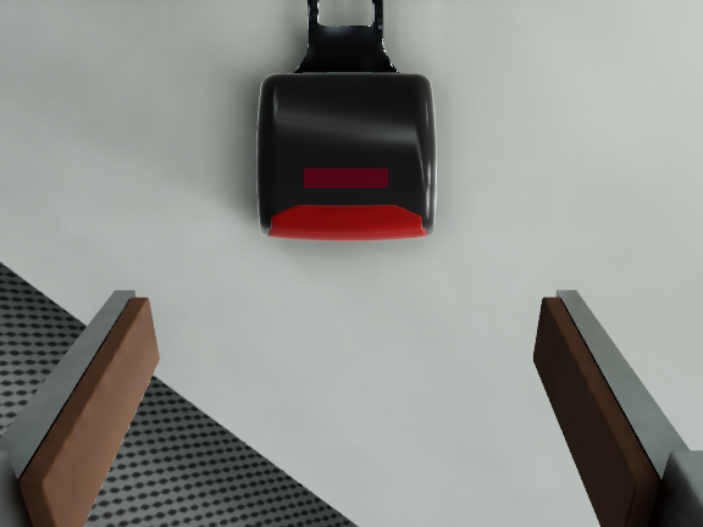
The distance between the lens and the surface at (314, 238) is 6.9 in.
The Euclidean distance from the surface at (536, 276) to the surface at (117, 360) measures 5.3 in.
The surface at (125, 342) sits 4.3 in from the camera.
Looking through the camera, the surface at (536, 276) is about 7.9 in away.
How much farther the surface at (221, 205) is than the surface at (117, 360) from the camera: 3.6 in.
